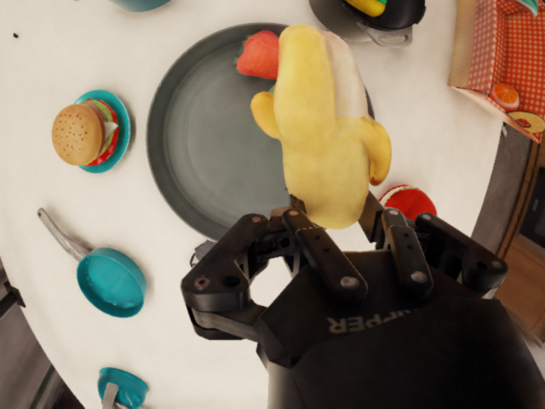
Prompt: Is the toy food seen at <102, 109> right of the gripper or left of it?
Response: left

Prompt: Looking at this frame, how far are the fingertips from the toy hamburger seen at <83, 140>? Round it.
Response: 23 cm

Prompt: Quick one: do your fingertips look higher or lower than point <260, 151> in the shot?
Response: lower

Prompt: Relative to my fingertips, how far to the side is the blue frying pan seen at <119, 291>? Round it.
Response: left 27 cm

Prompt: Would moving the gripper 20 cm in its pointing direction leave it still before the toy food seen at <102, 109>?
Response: no

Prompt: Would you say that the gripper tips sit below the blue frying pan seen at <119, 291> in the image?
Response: no

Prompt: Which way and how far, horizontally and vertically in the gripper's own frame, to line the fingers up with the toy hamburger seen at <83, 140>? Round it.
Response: left 22 cm, then up 4 cm

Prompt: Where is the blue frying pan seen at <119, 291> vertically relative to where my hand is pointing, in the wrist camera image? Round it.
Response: down 19 cm

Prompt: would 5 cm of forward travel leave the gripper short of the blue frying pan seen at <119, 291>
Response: yes

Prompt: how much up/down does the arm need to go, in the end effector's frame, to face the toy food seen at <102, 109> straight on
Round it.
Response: up 7 cm

